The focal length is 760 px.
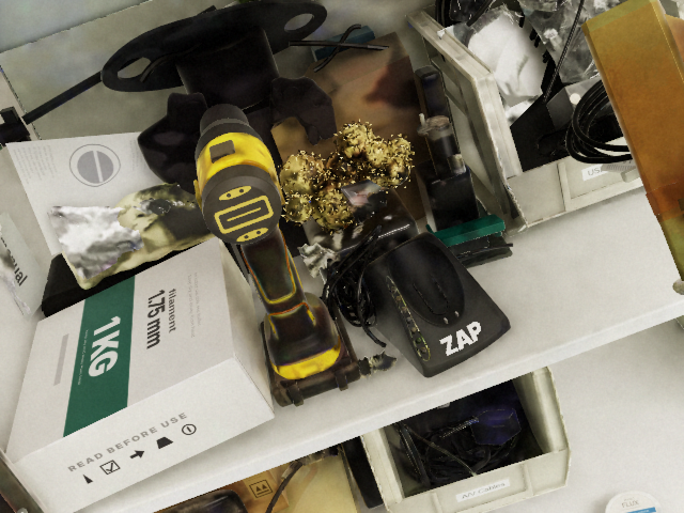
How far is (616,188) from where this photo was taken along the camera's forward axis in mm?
689

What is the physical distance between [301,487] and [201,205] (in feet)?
1.61

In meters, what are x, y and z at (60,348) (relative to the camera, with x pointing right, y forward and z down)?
(-0.250, 0.676, 0.082)

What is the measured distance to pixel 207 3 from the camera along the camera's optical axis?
0.79 metres

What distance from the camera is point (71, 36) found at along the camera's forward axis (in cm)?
77.8

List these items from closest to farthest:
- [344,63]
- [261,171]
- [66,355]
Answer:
1. [261,171]
2. [66,355]
3. [344,63]

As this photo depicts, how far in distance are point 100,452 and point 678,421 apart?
0.67 meters

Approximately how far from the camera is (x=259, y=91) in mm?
719

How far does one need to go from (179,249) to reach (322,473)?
1.120 feet

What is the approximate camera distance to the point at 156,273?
28.20 inches

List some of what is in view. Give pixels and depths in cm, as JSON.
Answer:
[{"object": "white filament box", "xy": [136, 353], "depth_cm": 62.1}, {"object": "black coiled cable", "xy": [606, 161], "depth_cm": 54.3}, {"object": "yellow black drill", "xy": [244, 201], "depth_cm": 51.2}, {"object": "black rod", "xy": [56, 103], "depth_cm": 69.8}, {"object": "black charger", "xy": [456, 325], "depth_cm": 62.8}]

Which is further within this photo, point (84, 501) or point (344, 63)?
point (344, 63)

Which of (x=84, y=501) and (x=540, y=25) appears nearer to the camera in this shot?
(x=84, y=501)

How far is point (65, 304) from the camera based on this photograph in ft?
2.41

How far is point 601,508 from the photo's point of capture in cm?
83.9

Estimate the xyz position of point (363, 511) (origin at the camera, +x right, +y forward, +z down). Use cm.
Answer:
(2.7, 92.5, 31.0)

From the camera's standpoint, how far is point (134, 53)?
68.8 cm

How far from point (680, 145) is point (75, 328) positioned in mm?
540
